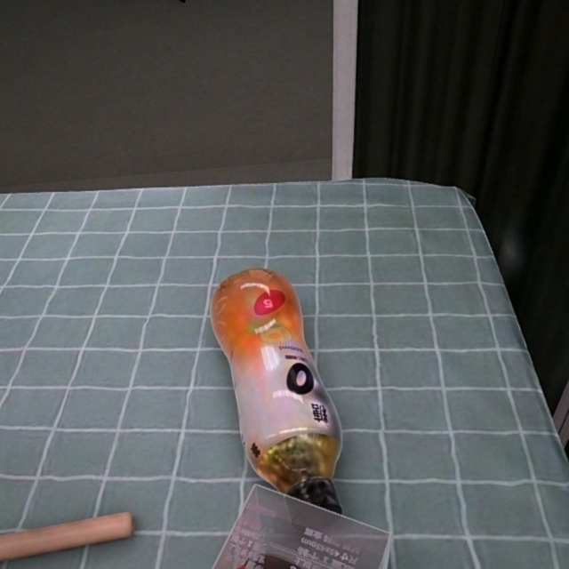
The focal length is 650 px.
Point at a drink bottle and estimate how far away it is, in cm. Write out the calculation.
Location: (258, 319)
Opposite edges: (234, 391), (317, 369)
Span in the image = sqrt((317 - 234)**2 + (391 - 369)**2) = 86 px
True span ~ 5.8 cm
Distance from the camera = focal length * true span / span in the image = 650 * 5.8 / 86 = 43.8 cm
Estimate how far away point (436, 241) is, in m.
0.614
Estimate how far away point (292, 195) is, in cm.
67.8
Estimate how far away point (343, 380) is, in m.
0.497
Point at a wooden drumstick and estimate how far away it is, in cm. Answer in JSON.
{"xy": [37, 536], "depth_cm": 40.0}
